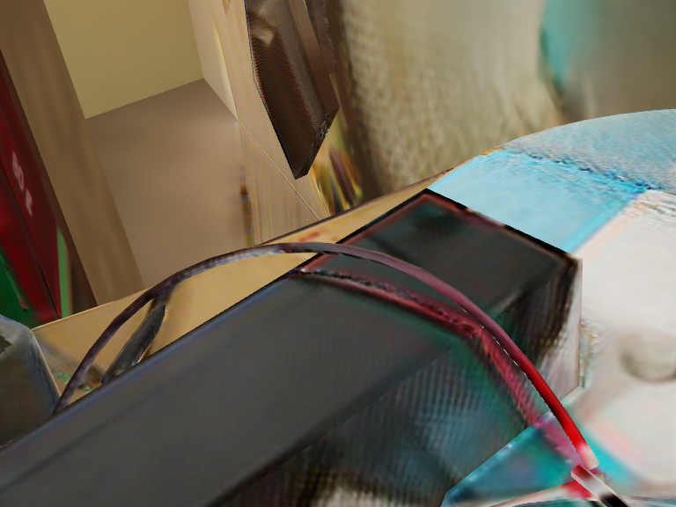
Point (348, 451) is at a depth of 5 inches.
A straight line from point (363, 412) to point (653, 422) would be 3 inches long.
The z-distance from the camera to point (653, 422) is 6 inches.
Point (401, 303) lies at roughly 6 inches from the camera.
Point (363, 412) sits 5 inches from the camera.
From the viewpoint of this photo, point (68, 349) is 11 inches away.
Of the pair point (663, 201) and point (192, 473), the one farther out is point (663, 201).
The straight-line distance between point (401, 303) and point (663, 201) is 5 inches.
